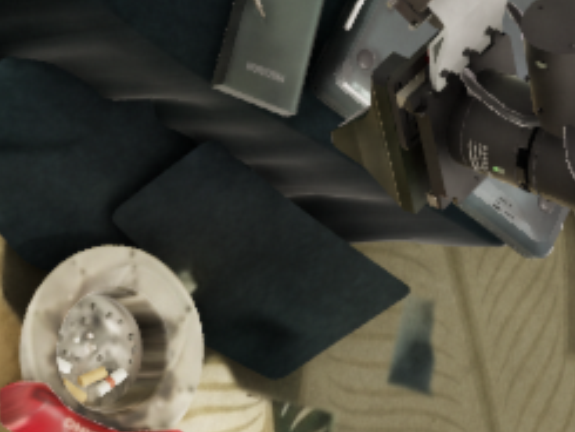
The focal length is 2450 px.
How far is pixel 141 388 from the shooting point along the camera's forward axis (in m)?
1.684

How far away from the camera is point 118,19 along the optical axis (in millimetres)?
1506

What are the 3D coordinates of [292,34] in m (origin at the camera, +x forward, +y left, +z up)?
(1.547, -0.003, 0.115)

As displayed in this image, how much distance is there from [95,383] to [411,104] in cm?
44.7

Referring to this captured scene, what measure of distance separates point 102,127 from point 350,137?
0.296 m

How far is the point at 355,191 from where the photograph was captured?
1.658 m

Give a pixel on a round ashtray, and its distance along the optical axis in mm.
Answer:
[160, 313], 1678 mm

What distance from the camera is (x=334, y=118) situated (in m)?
1.582

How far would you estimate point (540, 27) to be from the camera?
1253 millimetres

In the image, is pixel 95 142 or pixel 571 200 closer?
pixel 571 200

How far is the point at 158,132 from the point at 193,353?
0.154m

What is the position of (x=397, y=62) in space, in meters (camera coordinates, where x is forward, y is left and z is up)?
(1.332, -0.060, 0.084)

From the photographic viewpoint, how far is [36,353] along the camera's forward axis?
162.2 centimetres

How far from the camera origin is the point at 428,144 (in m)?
1.345

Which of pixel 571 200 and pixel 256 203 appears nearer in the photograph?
pixel 571 200

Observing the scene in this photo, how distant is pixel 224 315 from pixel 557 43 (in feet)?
1.805

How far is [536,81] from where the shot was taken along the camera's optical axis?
1.260 m
